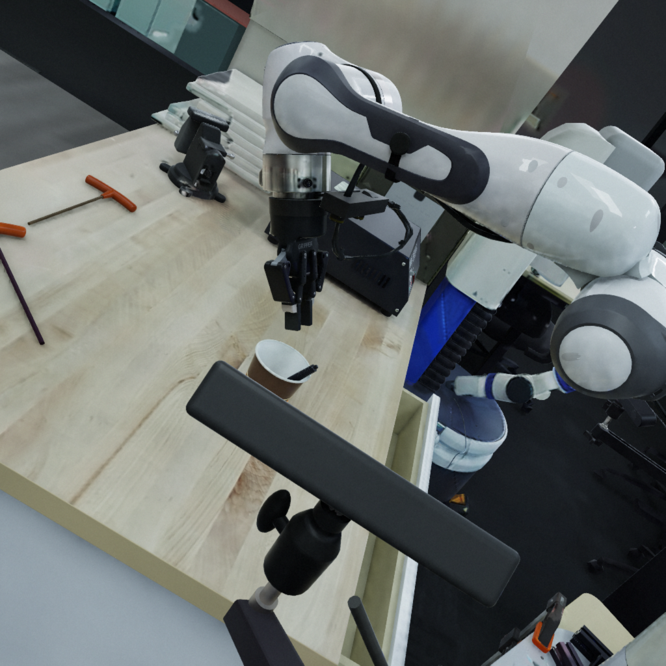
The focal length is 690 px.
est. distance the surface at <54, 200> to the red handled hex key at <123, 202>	0.14 metres
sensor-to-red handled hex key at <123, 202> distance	1.30 metres
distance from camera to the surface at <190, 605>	0.78 metres
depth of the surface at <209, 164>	1.48 metres
